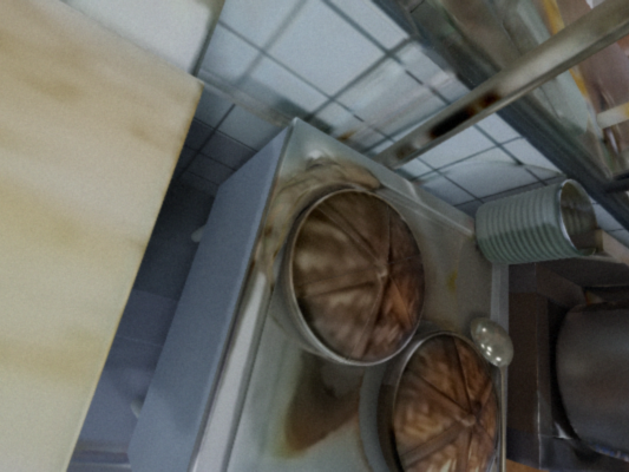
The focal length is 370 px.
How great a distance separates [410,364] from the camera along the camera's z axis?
0.628 meters

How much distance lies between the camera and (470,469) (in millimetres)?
634

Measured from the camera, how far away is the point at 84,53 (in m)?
0.388

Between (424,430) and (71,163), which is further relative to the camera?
(424,430)

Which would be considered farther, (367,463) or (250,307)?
(367,463)

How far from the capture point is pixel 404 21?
529 millimetres

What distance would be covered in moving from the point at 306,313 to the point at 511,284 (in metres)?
0.579

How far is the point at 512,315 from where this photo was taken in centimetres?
84.7

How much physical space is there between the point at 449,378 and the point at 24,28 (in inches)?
29.19

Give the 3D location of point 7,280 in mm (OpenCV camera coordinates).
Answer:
(-267, 39, 322)

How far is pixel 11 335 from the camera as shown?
316 mm

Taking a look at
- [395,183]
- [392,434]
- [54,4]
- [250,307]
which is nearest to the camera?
[54,4]

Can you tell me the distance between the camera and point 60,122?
36.5 cm

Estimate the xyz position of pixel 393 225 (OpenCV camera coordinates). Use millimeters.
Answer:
(140, -18, 653)

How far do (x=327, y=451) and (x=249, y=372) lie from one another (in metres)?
0.187

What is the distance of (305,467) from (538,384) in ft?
1.730

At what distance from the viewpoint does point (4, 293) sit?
31.9 centimetres
